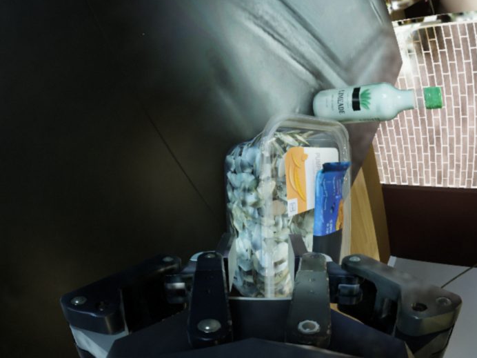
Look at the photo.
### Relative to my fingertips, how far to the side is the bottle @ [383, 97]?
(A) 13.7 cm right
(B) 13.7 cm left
A

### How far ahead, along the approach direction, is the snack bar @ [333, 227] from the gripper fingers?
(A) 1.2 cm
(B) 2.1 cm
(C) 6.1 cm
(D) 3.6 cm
C

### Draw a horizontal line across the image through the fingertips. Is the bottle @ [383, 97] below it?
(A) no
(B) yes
A

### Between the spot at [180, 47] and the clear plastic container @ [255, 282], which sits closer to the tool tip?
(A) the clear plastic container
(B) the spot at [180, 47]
A

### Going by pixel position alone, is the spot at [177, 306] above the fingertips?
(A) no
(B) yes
A

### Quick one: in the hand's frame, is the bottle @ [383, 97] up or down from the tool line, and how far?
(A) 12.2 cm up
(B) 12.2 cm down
A

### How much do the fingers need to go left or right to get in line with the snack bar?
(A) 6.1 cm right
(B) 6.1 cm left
A

